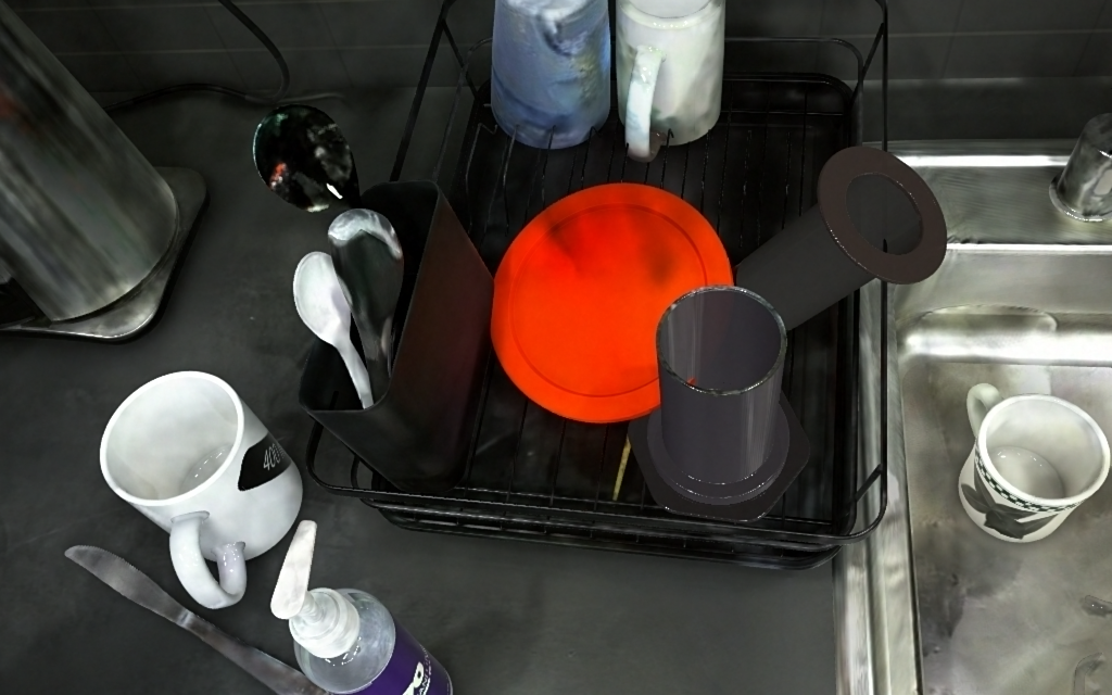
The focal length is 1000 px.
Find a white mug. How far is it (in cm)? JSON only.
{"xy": [175, 469], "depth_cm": 66.0}
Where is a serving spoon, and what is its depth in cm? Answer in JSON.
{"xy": [305, 161], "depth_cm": 55.9}
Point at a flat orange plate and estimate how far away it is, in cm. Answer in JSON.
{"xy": [575, 263], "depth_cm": 64.0}
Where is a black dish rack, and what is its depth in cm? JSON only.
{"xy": [824, 538], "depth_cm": 48.3}
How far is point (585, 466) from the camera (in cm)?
63.3
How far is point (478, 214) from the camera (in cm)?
74.8
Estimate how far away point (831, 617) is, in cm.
58.7
